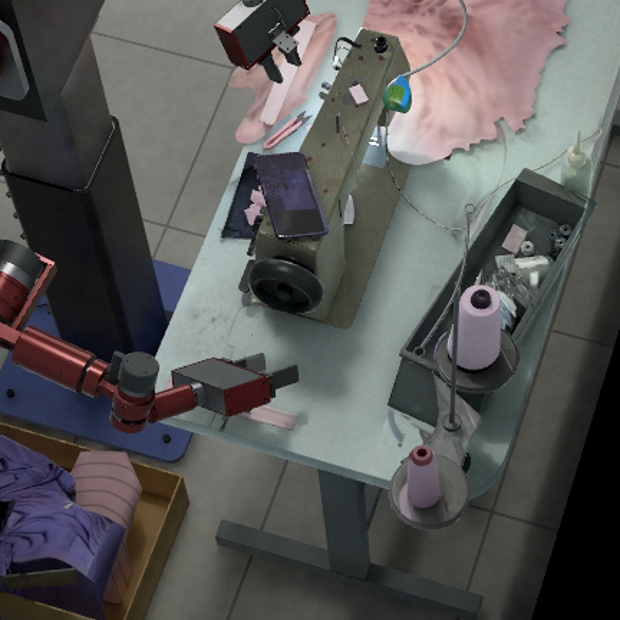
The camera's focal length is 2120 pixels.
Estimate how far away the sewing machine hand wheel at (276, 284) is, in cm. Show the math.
True size ≈ 11.9 cm
Endpoints: (248, 284), (322, 284)
Size in pixels = 322 − 248 = 74 px
Distance from the camera = focal length × true size / size in pixels = 2120 × 11.9 / 74 = 340.9 cm
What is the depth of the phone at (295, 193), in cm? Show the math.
True size ≈ 8.2 cm
Endpoints: (265, 203), (315, 188)
Size in pixels = √((315 − 265)² + (203 − 188)²) = 52 px
Distance from the camera = focal length × true size / size in pixels = 2120 × 8.2 / 52 = 334.3 cm
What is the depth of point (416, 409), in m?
3.398
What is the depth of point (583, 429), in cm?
422.2
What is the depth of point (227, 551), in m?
4.120
